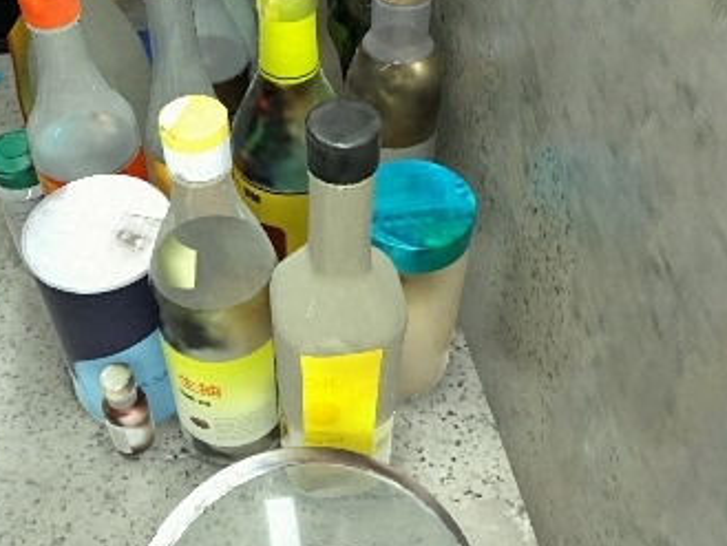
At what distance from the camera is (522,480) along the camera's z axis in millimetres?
532

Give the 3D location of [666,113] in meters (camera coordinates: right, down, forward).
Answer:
(0.105, -0.055, 0.317)

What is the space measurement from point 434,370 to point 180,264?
0.689 ft

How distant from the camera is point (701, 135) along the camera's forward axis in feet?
0.977

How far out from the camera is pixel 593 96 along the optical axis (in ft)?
1.215

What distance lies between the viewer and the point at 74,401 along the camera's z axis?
22.29 inches

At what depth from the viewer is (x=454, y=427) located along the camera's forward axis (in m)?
0.568

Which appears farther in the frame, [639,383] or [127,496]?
[127,496]

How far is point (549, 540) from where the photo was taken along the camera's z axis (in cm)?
50.0

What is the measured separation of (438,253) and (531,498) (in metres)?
0.160

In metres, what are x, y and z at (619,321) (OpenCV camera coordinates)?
(0.105, 0.020, 0.375)

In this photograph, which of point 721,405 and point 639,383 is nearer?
point 721,405

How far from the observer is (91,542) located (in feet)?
1.658

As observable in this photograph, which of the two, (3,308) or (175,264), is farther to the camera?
(3,308)

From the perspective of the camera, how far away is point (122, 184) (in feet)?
1.652

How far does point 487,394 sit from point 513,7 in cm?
25.1

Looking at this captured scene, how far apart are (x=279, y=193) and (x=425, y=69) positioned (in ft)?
0.442

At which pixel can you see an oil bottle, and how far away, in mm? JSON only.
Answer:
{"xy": [332, 328], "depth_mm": 408}

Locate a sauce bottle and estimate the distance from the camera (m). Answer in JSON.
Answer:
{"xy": [202, 246], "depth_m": 0.405}
